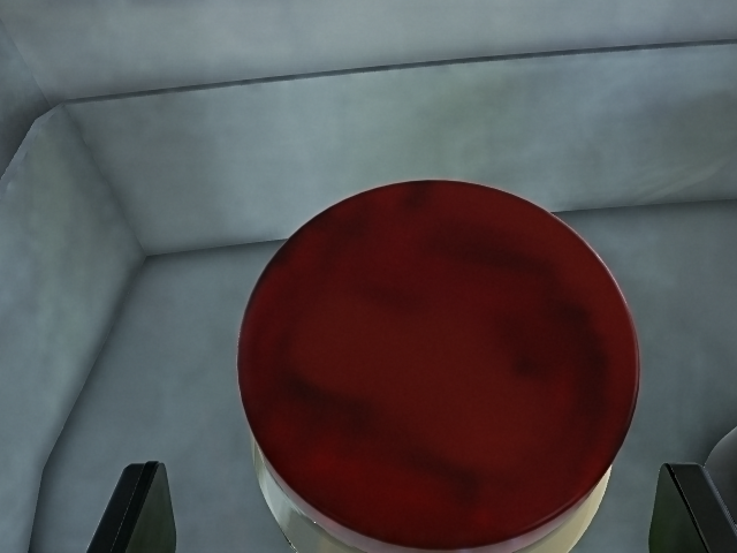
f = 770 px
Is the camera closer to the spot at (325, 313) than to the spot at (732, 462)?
yes
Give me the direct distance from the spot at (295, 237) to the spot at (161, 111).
approx 5.3 inches
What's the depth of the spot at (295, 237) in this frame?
About 5.1 inches from the camera.
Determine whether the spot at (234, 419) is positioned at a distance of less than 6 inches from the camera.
no
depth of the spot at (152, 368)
Roughly 11.3 inches.
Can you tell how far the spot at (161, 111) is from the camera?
About 9.6 inches.
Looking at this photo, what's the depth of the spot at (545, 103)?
The camera is 10.2 inches from the spot at (545, 103).
